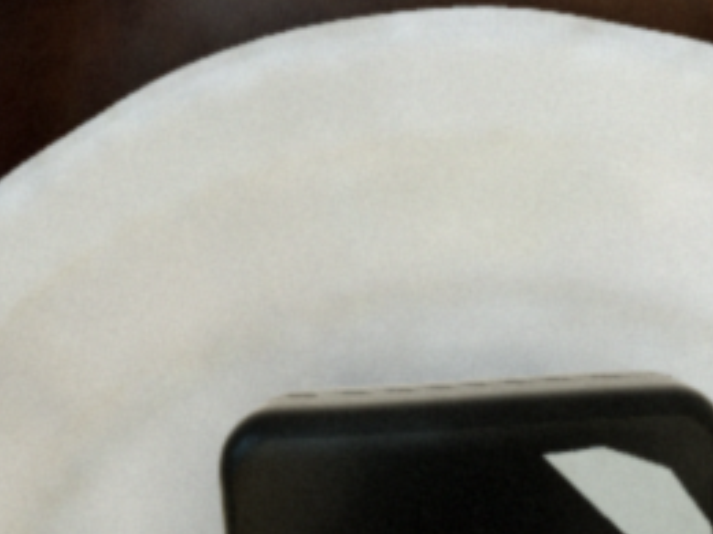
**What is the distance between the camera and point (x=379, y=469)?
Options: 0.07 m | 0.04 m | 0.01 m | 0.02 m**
0.07 m

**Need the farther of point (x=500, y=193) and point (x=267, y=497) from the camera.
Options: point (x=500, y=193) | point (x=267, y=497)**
point (x=500, y=193)

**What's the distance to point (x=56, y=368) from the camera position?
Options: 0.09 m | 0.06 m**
0.09 m

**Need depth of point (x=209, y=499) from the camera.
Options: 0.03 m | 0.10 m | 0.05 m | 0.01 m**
0.10 m

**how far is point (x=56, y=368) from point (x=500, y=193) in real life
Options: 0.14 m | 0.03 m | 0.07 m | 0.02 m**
0.07 m

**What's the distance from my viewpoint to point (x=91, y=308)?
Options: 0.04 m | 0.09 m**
0.09 m

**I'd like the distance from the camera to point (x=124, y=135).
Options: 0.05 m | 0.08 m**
0.08 m

